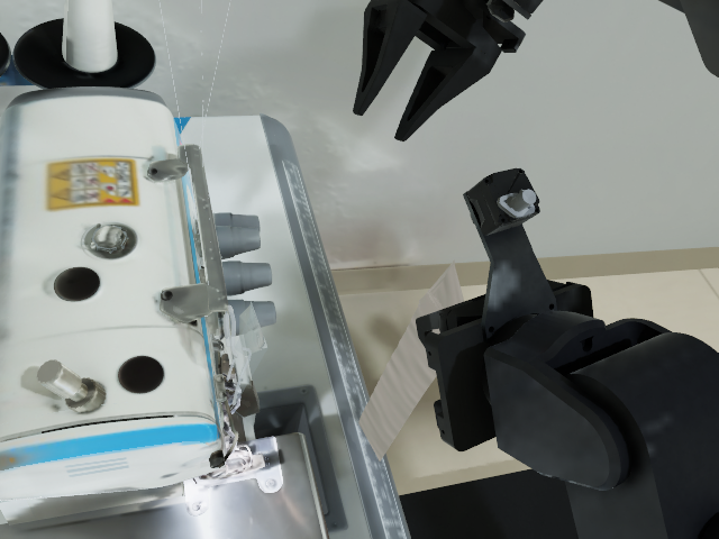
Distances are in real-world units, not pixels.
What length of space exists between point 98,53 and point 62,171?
9.84 inches

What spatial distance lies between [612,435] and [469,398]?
9.8 centimetres

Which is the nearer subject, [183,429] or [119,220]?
[183,429]

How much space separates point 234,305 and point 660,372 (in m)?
0.264

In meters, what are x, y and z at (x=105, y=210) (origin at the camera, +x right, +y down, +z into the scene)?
(-0.161, -0.037, 0.443)

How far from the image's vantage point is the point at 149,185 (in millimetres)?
468

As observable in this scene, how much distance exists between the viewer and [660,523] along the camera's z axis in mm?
274

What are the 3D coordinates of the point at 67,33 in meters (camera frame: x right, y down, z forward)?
(-0.269, -0.218, 0.648)

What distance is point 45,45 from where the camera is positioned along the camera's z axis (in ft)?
2.257

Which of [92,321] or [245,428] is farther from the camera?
[245,428]

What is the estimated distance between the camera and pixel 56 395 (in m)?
0.359

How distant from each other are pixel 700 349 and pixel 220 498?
1.044 ft

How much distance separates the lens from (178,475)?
41.4 cm

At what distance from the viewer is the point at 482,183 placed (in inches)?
13.57

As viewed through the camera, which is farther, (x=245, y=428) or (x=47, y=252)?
(x=245, y=428)

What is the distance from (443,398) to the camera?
360mm

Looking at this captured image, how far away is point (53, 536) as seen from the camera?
0.439 meters
